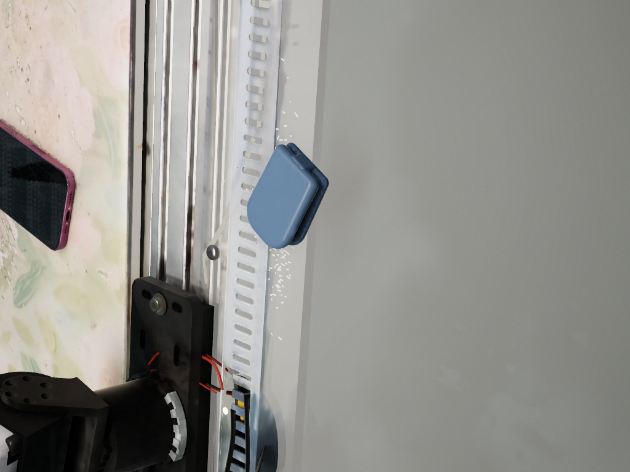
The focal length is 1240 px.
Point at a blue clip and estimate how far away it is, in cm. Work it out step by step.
Position in the image: (293, 196)
Opposite edges: (264, 242), (307, 157)
Span in pixels = √((307 − 264)² + (242 − 157)²) = 95 px
Real span ≈ 6.3 cm
Depth = focal length × real span / span in pixels = 1240 × 6.3 / 95 = 82.2 cm
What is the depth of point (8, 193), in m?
1.040
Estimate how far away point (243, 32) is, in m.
0.817
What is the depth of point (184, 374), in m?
0.878
